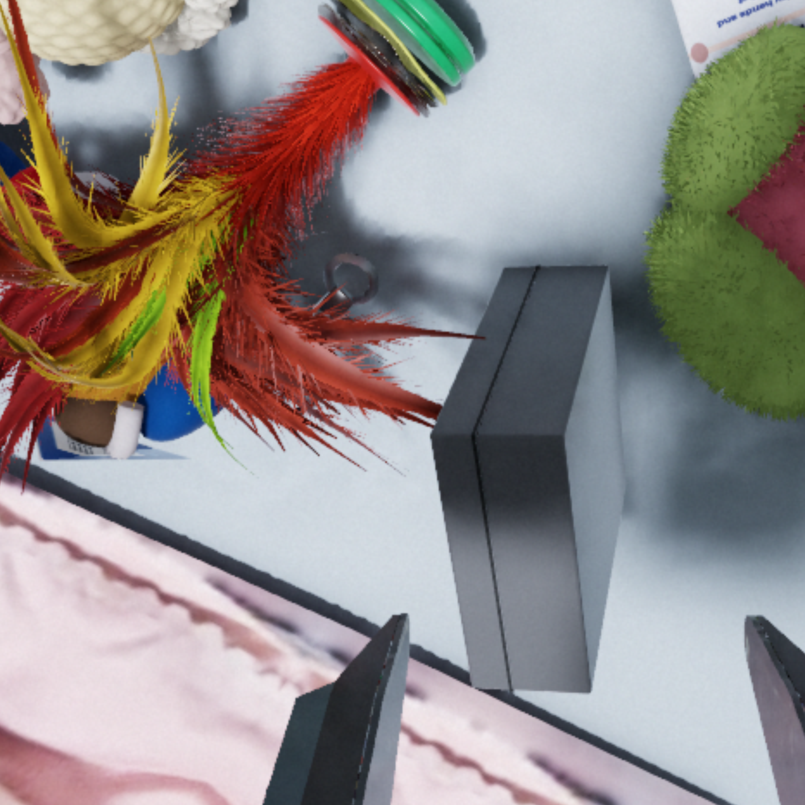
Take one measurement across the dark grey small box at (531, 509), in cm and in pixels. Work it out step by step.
Physical size ≈ 10.3 cm
Opposite edges: (512, 267), (547, 692)
Size in the image = √((547 − 512)² + (692 − 267)²) = 426 px
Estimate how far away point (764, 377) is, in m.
0.27
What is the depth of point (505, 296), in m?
0.29
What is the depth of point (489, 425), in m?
0.24
